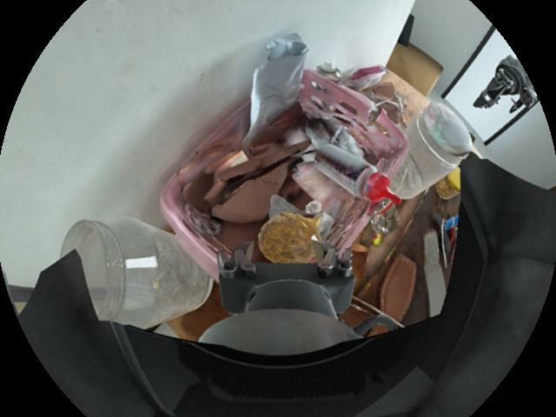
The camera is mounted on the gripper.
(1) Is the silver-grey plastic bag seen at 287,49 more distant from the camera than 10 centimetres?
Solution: yes
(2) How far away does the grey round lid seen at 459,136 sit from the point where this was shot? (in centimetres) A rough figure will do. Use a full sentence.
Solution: From the lens, the grey round lid seen at 459,136 is about 21 centimetres away.
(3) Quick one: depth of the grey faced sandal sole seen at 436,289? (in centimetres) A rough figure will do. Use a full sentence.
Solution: The grey faced sandal sole seen at 436,289 lies at roughly 29 centimetres from the camera.
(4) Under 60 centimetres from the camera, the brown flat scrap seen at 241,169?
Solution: yes
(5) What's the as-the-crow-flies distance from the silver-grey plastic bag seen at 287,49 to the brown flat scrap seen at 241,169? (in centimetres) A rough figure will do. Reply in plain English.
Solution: Straight-line distance, the silver-grey plastic bag seen at 287,49 to the brown flat scrap seen at 241,169: 20 centimetres.
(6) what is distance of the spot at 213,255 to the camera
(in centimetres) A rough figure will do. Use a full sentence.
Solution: Along the camera's viewing axis, the spot at 213,255 is 23 centimetres out.
